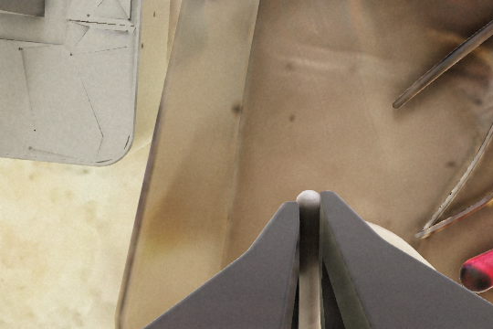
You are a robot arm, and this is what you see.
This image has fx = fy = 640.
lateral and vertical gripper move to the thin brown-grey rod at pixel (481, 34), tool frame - Right by 9.0 cm; down by 3.1 cm.
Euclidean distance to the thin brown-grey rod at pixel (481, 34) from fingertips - 21.8 cm.
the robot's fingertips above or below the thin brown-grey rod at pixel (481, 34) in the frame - Below.
